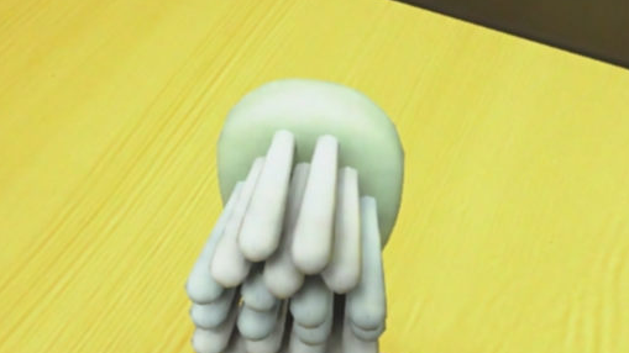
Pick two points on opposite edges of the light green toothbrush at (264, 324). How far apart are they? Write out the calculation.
Physical span ≈ 1.3 cm
Edge pixels: (190, 316), (377, 338)
Apparent span = √((377 - 190)² + (338 - 316)²) = 188 px
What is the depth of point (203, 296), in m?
0.052
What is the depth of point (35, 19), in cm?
49.4
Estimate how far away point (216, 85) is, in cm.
45.3
